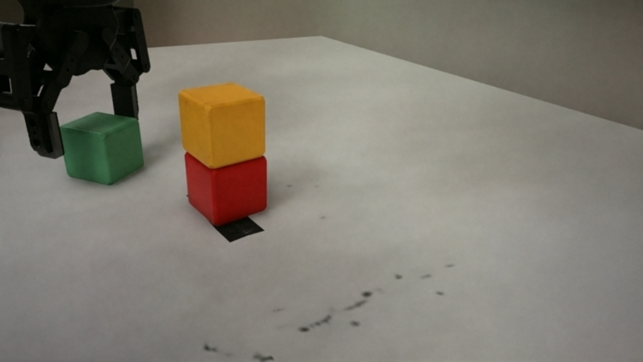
**Question:** I'd like the distance from the camera to point (95, 352).
**Answer:** From the lens, point (95, 352) is about 25.1 centimetres away.

**Question:** Relative to point (90, 0), how far back does point (84, 86) sit?
**Answer:** Along the optical axis, point (84, 86) lies beyond point (90, 0) by 33.3 centimetres.

**Question:** Estimate depth: the green block @ (110, 135).
**Answer:** The image puts the green block @ (110, 135) at a depth of 40.4 centimetres.

**Question:** What's the 3D distance the green block @ (110, 135) to the yellow block @ (210, 114)?
**Answer:** In the real scene, the green block @ (110, 135) and the yellow block @ (210, 114) are separated by 12.8 centimetres, point to point.

**Question:** What distance separates the yellow block @ (210, 114) from the camera?
**Answer:** The depth of the yellow block @ (210, 114) is 32.6 centimetres.

**Question:** Could you estimate how far the red block @ (244, 188) is from the camera?
**Answer:** Relative to the camera, the red block @ (244, 188) sits at a depth of 36.8 centimetres.

**Question:** Checking: how far is point (465, 207) from my camera right now?
**Answer:** The depth of point (465, 207) is 41.4 centimetres.

**Question:** distance camera point (134, 111)
**Answer:** The depth at point (134, 111) is 45.4 centimetres.

